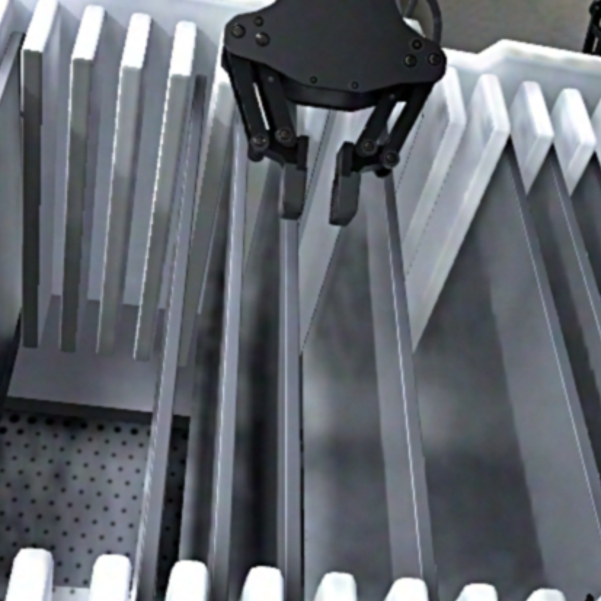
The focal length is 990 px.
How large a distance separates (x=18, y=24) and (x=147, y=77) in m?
0.069

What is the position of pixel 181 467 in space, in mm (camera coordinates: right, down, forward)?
(-70, 98, 586)

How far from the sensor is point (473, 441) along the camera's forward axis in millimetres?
493

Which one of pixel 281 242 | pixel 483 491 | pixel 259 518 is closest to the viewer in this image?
pixel 259 518

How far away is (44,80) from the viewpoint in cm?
46.1

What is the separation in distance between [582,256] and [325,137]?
0.163 meters

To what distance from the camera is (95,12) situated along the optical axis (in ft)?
1.556

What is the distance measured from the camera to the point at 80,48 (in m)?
0.453

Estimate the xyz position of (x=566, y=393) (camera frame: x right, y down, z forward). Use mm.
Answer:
(105, 37, 390)

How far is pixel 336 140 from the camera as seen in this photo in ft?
1.690

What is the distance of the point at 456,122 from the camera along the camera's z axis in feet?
1.561

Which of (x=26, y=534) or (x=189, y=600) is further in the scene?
(x=26, y=534)

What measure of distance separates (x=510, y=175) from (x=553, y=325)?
9.7cm

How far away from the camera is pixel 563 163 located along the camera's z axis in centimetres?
50.0

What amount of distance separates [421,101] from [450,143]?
9.6 centimetres

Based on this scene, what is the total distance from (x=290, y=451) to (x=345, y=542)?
115 millimetres

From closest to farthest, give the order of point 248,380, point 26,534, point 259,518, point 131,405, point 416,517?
point 416,517
point 259,518
point 248,380
point 26,534
point 131,405

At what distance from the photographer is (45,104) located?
0.475m

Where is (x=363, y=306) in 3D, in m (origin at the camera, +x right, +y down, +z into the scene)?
(0.030, 0.003, 0.467)

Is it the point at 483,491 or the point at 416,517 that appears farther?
the point at 483,491

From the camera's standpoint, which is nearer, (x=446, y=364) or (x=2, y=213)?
(x=2, y=213)

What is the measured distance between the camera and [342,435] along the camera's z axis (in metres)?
0.480

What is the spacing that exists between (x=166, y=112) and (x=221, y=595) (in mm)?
248
